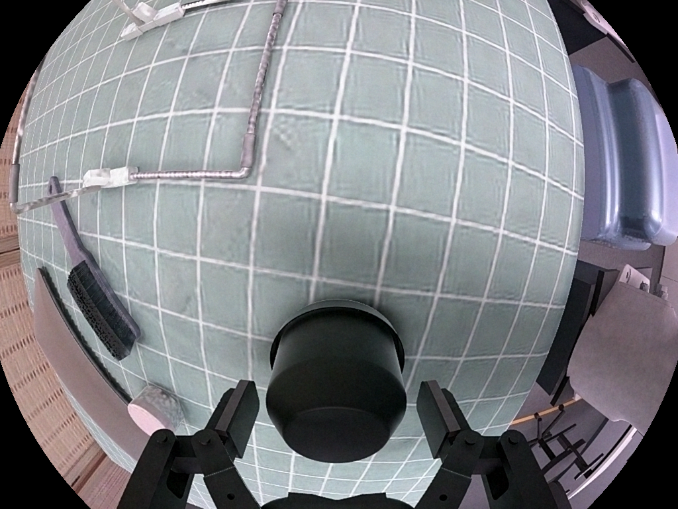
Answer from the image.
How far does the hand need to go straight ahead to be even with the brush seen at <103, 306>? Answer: 0.021 meters
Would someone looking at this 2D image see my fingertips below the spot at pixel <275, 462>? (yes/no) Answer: no
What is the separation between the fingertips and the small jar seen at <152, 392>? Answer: 0.188 meters
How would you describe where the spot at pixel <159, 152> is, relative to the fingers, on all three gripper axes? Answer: left 0.121 meters, up 0.136 meters, forward 0.038 meters
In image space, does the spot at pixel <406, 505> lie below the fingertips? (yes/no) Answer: yes
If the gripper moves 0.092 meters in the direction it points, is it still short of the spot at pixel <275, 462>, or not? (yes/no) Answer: no
